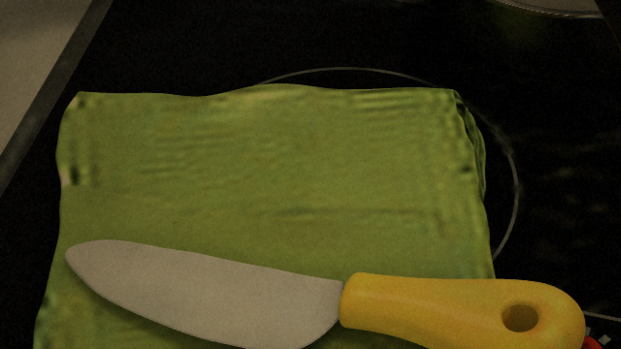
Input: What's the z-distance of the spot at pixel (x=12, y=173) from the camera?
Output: 0.513 m.
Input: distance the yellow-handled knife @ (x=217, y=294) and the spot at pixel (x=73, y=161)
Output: 0.063 m.
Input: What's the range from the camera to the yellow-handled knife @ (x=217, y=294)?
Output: 0.466 m.
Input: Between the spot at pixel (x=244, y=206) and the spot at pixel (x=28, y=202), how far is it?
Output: 0.058 m.
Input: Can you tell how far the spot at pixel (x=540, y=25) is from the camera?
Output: 0.509 m.
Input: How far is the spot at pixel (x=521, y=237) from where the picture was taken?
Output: 0.489 m.
